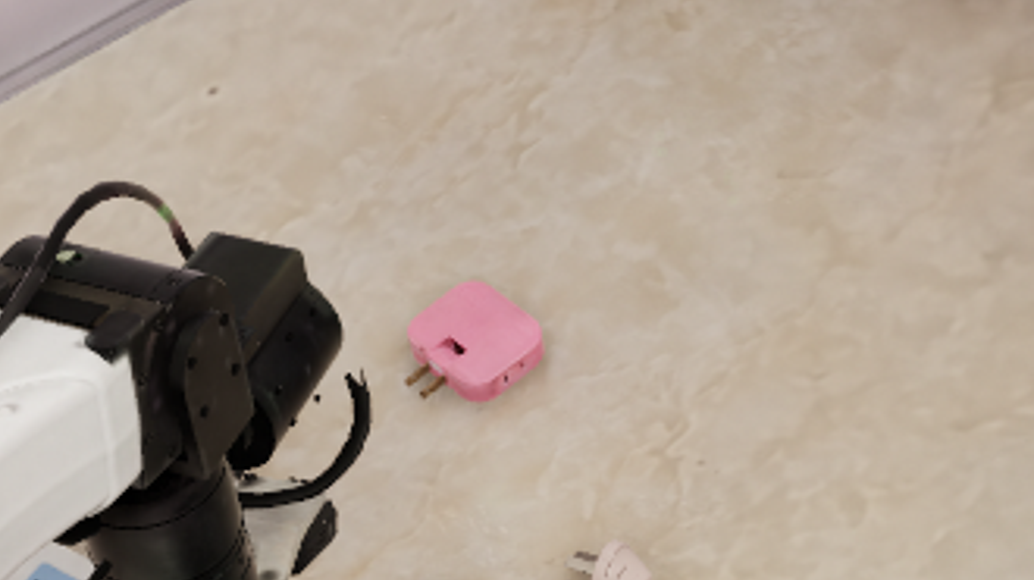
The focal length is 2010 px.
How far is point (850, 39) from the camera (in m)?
1.201
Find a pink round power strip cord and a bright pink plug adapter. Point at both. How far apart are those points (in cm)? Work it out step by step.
Pink round power strip cord: pixel (621, 575), depth ≈ 96.6 cm
Bright pink plug adapter: pixel (465, 358), depth ≈ 108.0 cm
Difference across the image ≈ 13.5 cm
Depth difference = 108.0 - 96.6 = 11.4 cm
Straight-line distance = √(difference across the image² + depth difference²) = √(13.5² + 11.4²) = 17.7 cm
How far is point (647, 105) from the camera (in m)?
1.195
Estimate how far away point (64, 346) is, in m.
0.608
